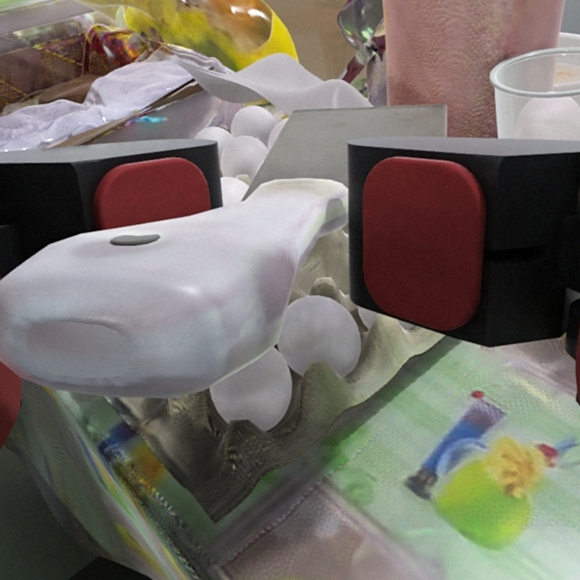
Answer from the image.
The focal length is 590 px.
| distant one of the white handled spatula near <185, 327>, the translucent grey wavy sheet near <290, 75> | the translucent grey wavy sheet |
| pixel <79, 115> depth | 50.9 centimeters |
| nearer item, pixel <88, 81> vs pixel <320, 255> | pixel <320, 255> |
